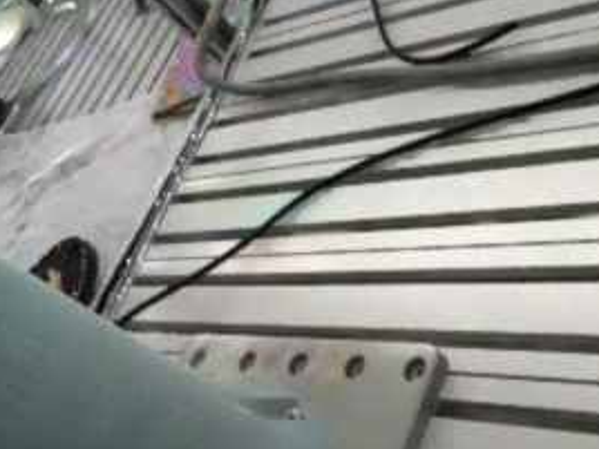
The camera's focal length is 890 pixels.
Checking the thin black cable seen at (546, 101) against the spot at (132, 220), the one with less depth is the thin black cable seen at (546, 101).
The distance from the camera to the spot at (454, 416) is 0.460 meters.
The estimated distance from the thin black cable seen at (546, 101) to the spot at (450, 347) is 0.161 meters.
